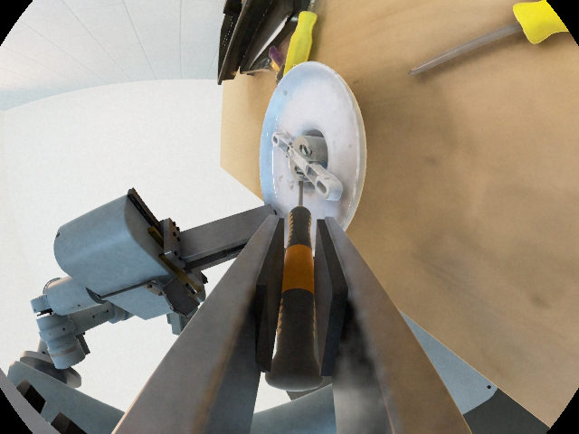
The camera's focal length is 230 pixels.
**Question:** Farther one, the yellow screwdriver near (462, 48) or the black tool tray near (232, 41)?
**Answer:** The black tool tray

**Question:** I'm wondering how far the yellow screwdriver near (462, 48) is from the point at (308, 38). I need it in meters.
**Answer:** About 0.176 m

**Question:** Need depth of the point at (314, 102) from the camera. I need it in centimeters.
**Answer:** About 15.0 cm

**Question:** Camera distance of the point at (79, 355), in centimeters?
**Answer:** About 16.2 cm

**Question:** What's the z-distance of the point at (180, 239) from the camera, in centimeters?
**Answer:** About 18.8 cm

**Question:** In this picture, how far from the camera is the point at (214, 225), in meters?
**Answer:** About 0.198 m

